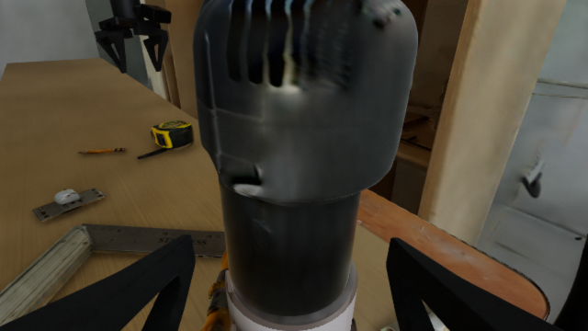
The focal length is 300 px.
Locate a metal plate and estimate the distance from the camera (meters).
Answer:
[62, 206], 0.381 meters

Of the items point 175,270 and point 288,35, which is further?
point 175,270

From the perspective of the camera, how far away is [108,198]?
41.0 cm

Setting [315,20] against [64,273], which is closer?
[315,20]

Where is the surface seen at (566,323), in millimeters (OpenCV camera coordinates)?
(56, 32, 61)

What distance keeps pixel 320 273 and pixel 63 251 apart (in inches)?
12.01

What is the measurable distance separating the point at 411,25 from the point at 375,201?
0.38 m

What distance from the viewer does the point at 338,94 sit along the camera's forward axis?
0.08 metres

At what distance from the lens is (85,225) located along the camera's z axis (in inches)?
13.55

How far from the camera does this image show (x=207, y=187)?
440mm

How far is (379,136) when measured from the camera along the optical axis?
0.09 metres

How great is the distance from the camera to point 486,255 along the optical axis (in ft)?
1.15

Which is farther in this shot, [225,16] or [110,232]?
[110,232]

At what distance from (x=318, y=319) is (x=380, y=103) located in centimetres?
9.8

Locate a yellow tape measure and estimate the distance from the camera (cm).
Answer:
(171, 131), 53.2 cm

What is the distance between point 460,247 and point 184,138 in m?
0.47

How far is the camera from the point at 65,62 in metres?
1.44

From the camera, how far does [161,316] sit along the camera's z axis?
9.3 cm

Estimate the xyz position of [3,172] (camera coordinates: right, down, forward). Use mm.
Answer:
(-458, 11, 469)
